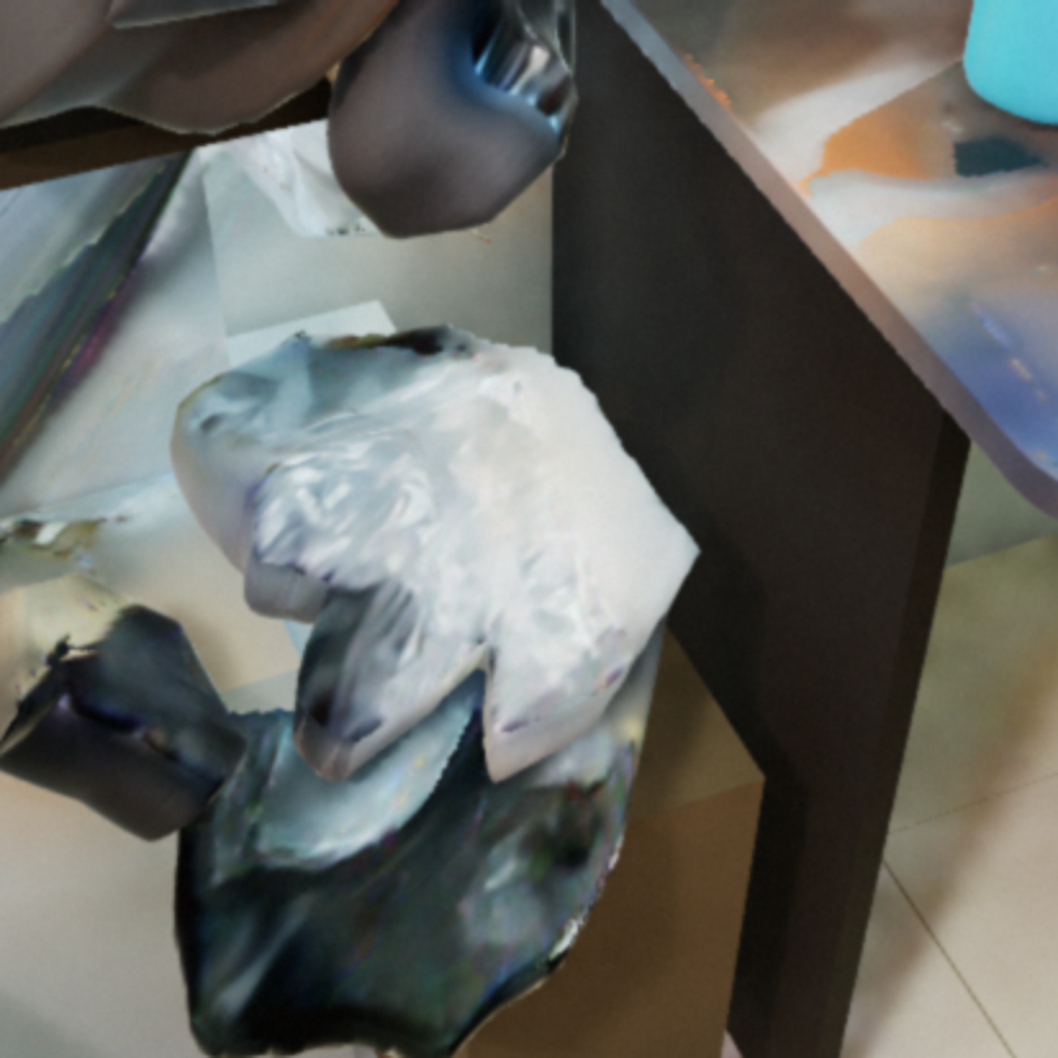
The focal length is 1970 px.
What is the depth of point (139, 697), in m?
0.907
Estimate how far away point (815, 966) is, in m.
1.180
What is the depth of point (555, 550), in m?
0.928
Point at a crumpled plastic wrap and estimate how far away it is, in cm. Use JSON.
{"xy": [440, 514], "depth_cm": 94.0}
